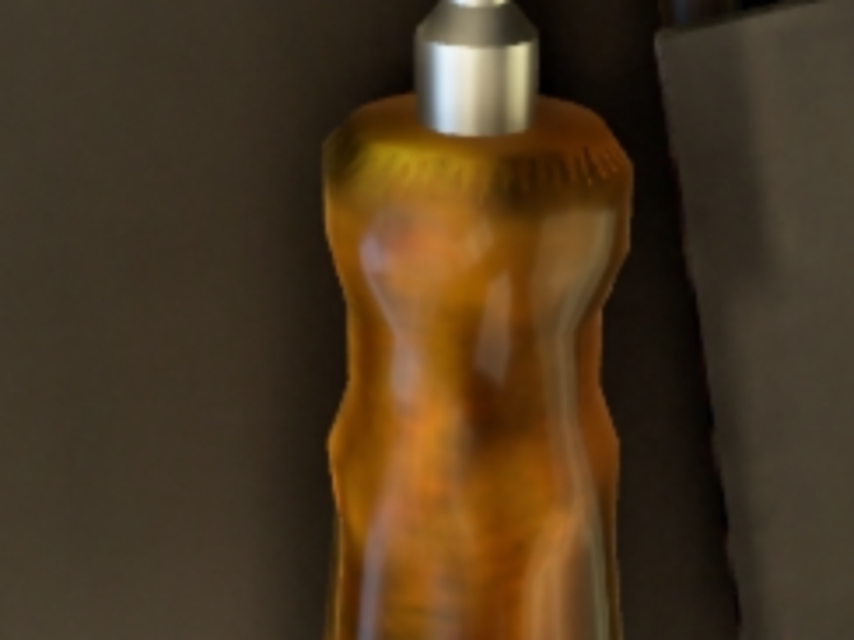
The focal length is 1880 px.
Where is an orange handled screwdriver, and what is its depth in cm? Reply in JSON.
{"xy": [533, 225], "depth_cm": 15.9}
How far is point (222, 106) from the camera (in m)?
0.179
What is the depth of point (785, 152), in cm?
18.1
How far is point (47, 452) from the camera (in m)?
0.191
